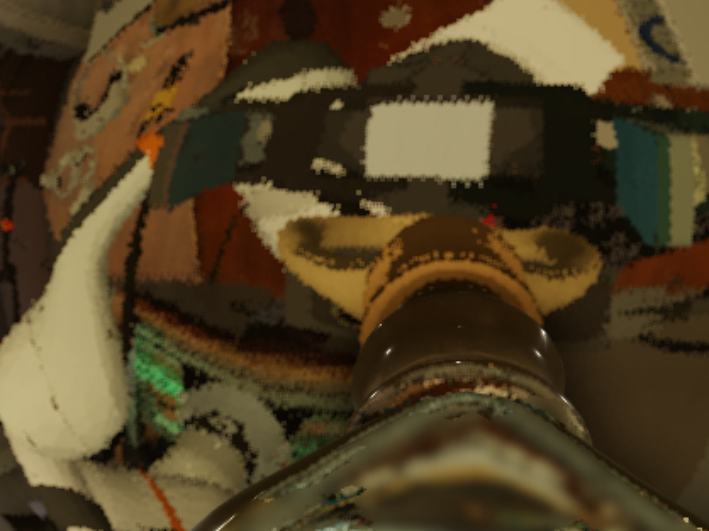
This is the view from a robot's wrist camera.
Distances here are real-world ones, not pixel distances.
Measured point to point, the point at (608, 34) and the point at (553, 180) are one centimetre apart.
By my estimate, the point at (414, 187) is thirteen centimetres from the camera.
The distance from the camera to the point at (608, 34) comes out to thirteen centimetres.
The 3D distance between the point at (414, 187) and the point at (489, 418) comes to two centimetres.
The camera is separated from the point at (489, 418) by twelve centimetres.
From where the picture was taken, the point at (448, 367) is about twelve centimetres away.
